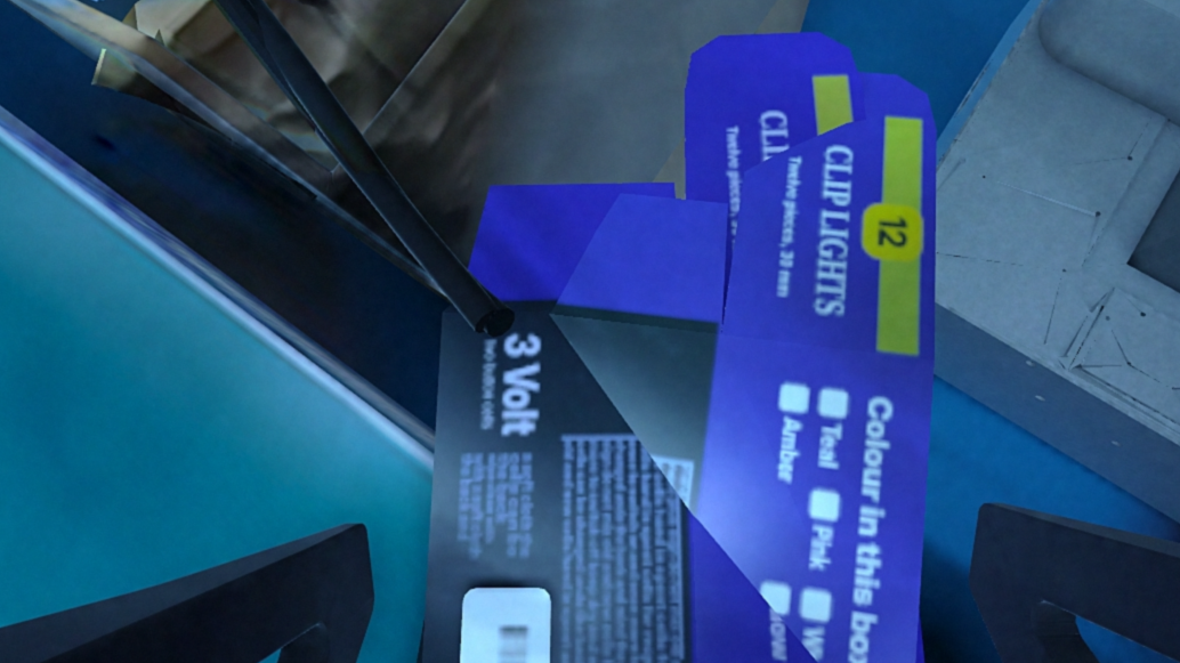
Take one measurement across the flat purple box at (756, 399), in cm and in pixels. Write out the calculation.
Actual span ~ 5.2 cm
Opposite edges: (608, 398), (932, 402)
Span in pixels = sqrt((932 - 608)**2 + (402 - 398)**2) = 324 px
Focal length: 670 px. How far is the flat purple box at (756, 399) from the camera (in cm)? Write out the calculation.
Distance from the camera = focal length * actual span / span in pixels = 670 * 5.2 / 324 = 10.8 cm
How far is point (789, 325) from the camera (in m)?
0.11
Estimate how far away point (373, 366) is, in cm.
90.5
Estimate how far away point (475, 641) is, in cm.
10.2
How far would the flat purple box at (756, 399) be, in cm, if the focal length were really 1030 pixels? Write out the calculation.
Distance from the camera = focal length * actual span / span in pixels = 1030 * 5.2 / 324 = 16.5 cm
